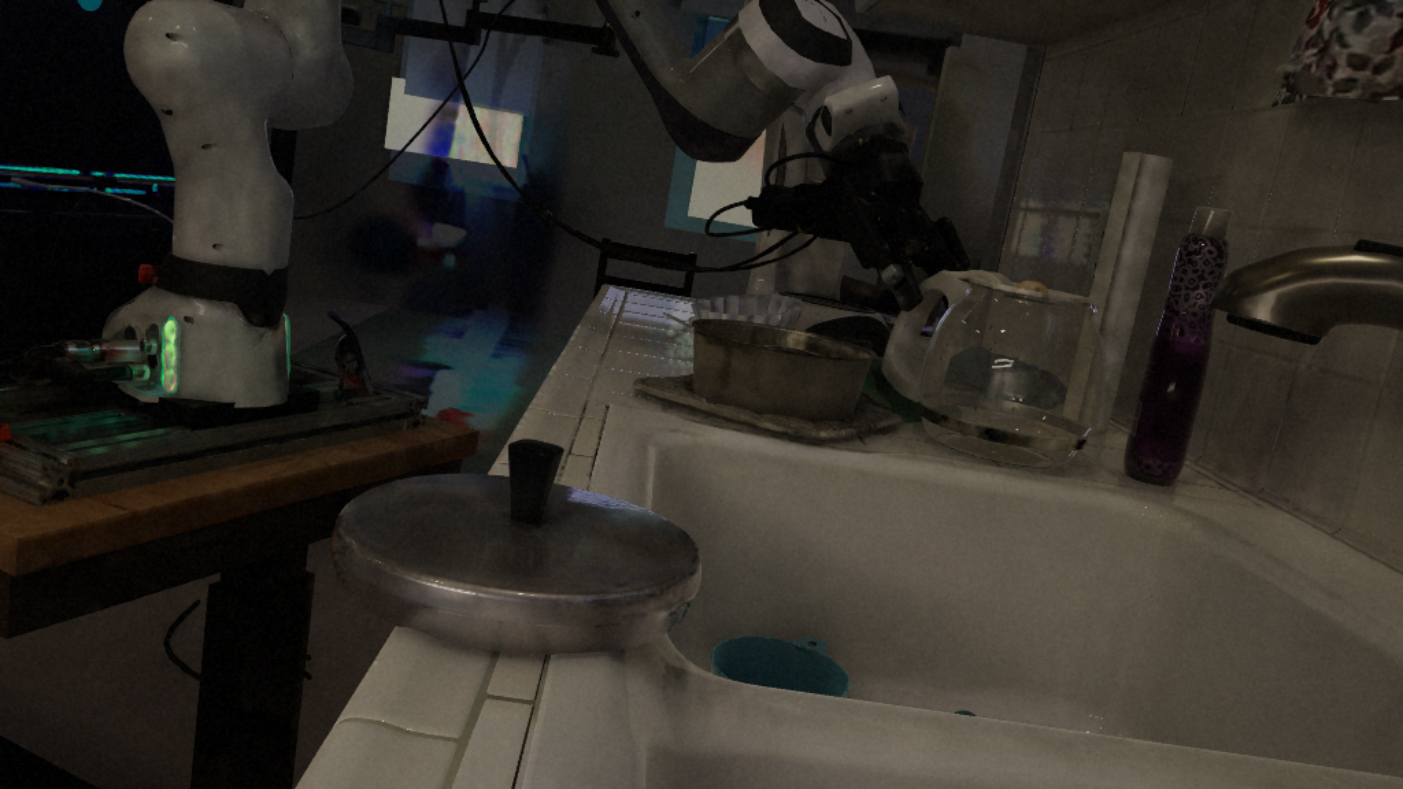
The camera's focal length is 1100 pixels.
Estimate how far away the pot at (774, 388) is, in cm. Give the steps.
Actual size ~ 14.2 cm
Opposite edges: (693, 359), (863, 384)
Size in pixels = sqrt((863 - 693)**2 + (384 - 359)**2) = 172 px
Distance from the camera = focal length * actual size / size in pixels = 1100 * 14.2 / 172 = 90.8 cm
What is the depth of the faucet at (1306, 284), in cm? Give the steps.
Actual size ~ 5.0 cm
Opposite edges: (1301, 248), (1316, 344)
Size in pixels = sqrt((1316 - 1301)**2 + (344 - 248)**2) = 97 px
Distance from the camera = focal length * actual size / size in pixels = 1100 * 5.0 / 97 = 56.7 cm
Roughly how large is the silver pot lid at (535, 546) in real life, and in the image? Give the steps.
Actual size ~ 15.2 cm
Opposite edges: (330, 546), (697, 546)
Size in pixels = 697 - 330 = 367 px
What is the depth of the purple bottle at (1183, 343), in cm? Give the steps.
Actual size ~ 23.2 cm
Opposite edges: (1148, 483), (1219, 208)
Size in pixels = sqrt((1219 - 1148)**2 + (483 - 208)**2) = 284 px
Distance from the camera = focal length * actual size / size in pixels = 1100 * 23.2 / 284 = 89.9 cm
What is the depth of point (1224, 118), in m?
1.124
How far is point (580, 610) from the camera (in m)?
0.405
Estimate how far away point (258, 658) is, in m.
1.142
